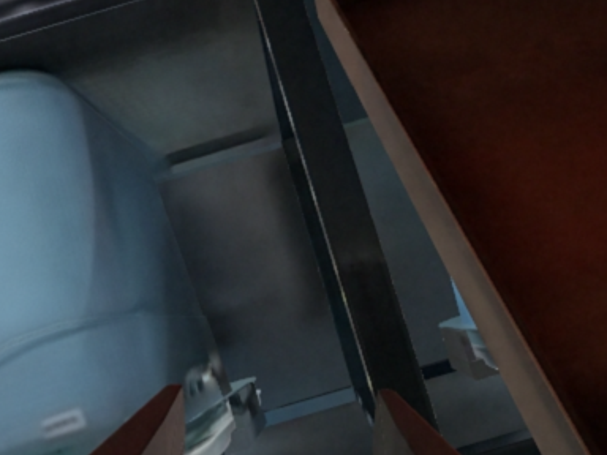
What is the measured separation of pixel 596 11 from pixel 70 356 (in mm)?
309

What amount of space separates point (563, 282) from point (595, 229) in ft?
0.073

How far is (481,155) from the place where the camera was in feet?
0.679

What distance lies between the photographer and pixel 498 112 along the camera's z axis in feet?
0.719

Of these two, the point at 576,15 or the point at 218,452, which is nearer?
the point at 576,15

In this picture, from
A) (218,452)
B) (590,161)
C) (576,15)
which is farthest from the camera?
(218,452)

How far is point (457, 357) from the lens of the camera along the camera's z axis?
1.507 feet

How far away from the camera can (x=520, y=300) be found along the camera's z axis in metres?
0.168

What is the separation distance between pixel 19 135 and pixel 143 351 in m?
0.154

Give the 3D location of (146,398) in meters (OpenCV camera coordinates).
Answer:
(-0.089, 0.097, 0.328)

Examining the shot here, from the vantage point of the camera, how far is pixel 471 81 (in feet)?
0.768

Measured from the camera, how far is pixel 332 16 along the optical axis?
0.248 m

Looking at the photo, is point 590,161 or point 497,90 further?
point 497,90

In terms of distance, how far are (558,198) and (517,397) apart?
7.1cm

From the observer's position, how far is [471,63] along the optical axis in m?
0.241

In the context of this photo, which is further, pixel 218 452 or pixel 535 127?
pixel 218 452

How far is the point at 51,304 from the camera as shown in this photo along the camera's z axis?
12.75 inches

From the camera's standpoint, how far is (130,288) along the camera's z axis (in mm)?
368

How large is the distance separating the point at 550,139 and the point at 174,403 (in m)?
0.163

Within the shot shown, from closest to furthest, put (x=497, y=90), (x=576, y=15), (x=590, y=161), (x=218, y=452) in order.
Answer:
(x=590, y=161), (x=497, y=90), (x=576, y=15), (x=218, y=452)

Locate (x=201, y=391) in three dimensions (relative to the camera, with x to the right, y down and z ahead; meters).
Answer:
(-0.076, 0.122, 0.433)

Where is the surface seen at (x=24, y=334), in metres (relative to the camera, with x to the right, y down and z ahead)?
(-0.157, 0.060, 0.321)

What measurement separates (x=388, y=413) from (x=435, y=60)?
184mm
